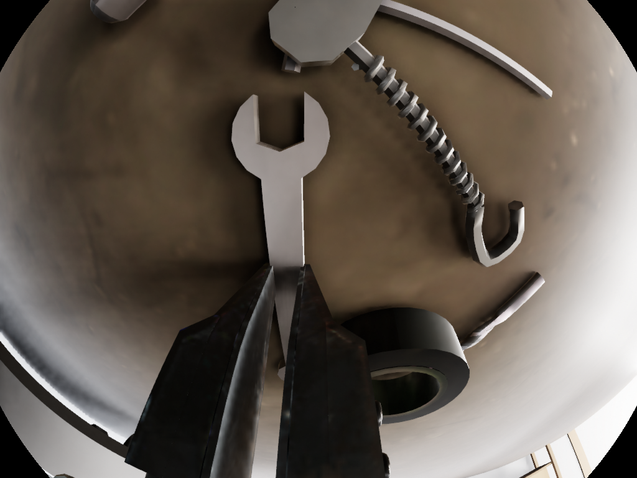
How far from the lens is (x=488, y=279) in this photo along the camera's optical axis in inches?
2.99

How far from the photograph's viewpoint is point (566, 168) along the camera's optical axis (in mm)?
54

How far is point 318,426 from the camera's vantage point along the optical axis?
0.025m

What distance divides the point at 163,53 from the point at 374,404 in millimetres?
86

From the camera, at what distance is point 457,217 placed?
2.54 inches

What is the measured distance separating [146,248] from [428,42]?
0.337 feet

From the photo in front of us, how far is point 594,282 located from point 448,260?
13.2 cm

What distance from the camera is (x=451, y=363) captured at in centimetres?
6.4

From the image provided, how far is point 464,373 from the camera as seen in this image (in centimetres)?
6.6

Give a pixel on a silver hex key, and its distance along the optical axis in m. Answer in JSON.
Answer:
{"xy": [437, 25], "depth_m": 0.037}

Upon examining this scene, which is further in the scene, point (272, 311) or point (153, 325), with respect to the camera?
point (153, 325)

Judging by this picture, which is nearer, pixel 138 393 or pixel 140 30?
pixel 140 30

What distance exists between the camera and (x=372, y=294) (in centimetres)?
7.8

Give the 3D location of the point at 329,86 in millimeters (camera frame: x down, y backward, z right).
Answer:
(-35, -49, 2)

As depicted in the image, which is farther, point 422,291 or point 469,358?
point 469,358

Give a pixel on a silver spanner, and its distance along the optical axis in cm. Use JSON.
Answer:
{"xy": [298, 161], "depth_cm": 5.3}

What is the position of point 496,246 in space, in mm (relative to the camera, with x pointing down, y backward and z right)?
(3, -66, 57)

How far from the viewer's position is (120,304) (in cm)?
8.4

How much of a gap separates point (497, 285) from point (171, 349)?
0.342 feet
